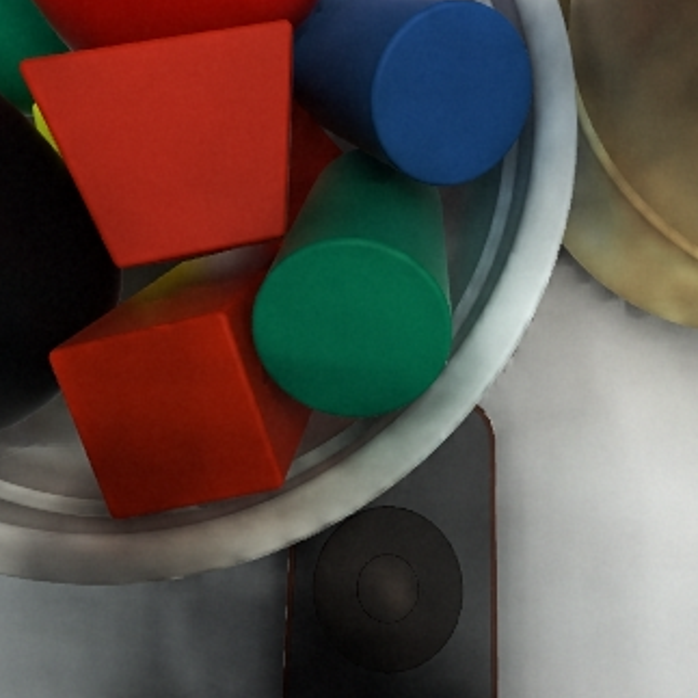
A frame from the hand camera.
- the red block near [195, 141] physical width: 3 cm
